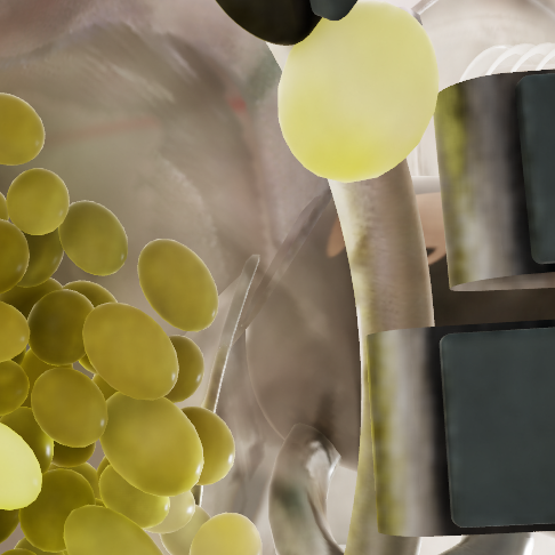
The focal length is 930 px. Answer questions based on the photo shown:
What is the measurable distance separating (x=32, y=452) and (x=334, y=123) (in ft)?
0.413

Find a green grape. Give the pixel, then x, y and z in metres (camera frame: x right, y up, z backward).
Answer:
(370, 83), at (0.010, 0.021, -0.106)

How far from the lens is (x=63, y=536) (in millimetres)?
204

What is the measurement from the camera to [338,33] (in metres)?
0.110

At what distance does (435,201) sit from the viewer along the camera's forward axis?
0.271 meters

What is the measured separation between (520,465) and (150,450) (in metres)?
0.110

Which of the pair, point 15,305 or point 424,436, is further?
point 15,305

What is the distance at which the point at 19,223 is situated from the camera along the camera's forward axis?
0.645 ft

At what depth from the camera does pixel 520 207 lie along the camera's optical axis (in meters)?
0.112

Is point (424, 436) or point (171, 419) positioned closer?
point (424, 436)

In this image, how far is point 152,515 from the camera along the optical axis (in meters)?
0.211

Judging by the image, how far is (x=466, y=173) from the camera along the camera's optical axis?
0.115 m

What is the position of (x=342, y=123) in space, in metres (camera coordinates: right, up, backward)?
(0.007, 0.017, -0.106)

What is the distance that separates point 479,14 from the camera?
0.372 m

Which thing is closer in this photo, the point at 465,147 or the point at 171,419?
the point at 465,147

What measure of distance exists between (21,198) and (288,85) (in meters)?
0.100

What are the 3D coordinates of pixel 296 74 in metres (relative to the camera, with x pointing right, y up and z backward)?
(0.002, 0.023, -0.110)
